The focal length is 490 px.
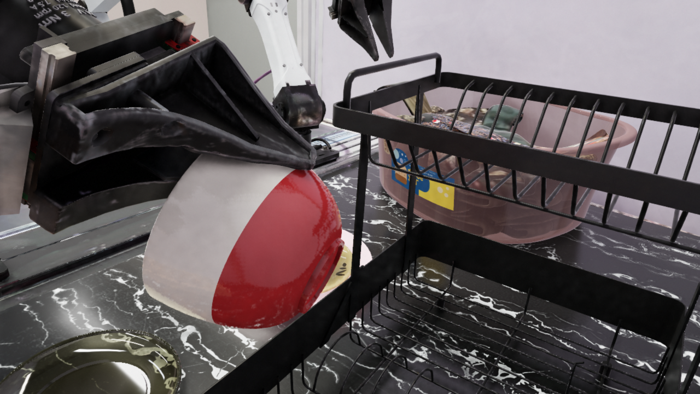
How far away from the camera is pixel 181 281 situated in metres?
0.228

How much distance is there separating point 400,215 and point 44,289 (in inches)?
19.78

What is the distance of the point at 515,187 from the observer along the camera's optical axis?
0.330 meters

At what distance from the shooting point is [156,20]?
0.221 meters

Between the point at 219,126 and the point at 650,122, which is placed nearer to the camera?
the point at 219,126

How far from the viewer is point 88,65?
191 mm

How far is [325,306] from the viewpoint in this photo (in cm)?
43.3

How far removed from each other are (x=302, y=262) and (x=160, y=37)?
0.125m

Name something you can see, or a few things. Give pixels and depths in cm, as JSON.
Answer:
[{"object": "black dish rack", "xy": [584, 297], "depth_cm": 49.7}]

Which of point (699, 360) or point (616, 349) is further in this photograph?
point (616, 349)

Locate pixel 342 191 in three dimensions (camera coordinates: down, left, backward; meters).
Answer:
(-0.009, 0.013, -0.868)

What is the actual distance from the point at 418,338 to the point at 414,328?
0.83 inches

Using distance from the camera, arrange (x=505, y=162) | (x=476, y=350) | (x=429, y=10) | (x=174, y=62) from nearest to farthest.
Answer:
(x=174, y=62), (x=505, y=162), (x=476, y=350), (x=429, y=10)

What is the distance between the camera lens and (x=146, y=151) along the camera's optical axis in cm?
23.0

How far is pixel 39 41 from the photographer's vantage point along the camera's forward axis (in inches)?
6.47

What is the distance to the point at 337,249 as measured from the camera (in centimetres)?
27.4

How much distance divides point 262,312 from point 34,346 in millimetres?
385

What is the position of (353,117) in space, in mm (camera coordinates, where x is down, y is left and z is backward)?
(-55, -2, -340)
